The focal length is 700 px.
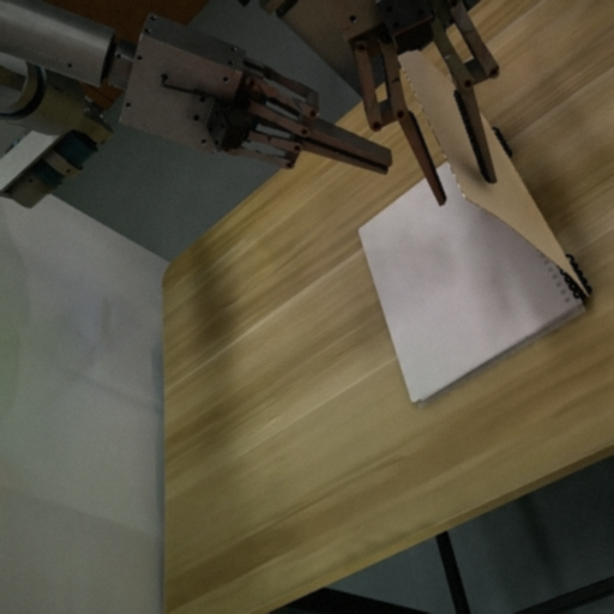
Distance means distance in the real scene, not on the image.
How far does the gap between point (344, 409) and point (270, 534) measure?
0.16 m

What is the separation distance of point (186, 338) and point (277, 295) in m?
0.19

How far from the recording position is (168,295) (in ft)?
3.70

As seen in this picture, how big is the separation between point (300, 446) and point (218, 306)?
303 mm

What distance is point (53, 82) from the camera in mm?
659

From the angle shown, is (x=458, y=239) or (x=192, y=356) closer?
(x=458, y=239)

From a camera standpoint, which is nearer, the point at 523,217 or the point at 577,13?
the point at 523,217

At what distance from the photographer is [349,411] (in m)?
0.76

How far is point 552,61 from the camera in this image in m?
0.77

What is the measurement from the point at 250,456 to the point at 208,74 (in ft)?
1.51

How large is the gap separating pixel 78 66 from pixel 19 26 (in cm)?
4.8

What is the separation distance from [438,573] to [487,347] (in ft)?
3.06

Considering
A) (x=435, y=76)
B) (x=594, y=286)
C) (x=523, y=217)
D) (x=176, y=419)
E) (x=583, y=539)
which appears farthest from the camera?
(x=583, y=539)

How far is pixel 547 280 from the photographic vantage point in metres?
0.64

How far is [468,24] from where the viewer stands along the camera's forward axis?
1.528ft

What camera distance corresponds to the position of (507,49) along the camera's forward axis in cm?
82.5

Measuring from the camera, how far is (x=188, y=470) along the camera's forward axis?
904mm

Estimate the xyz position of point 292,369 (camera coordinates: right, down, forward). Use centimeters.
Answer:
(-1.8, 7.6, 84.9)

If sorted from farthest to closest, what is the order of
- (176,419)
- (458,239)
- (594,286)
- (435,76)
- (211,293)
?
(211,293) > (176,419) > (458,239) > (435,76) > (594,286)

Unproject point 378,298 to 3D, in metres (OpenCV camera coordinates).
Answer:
(0.081, -0.010, 0.800)

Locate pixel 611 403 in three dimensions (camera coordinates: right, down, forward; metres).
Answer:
(0.245, 0.078, 0.567)

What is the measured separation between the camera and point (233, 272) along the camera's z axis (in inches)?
40.42

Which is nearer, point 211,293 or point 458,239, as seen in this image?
point 458,239
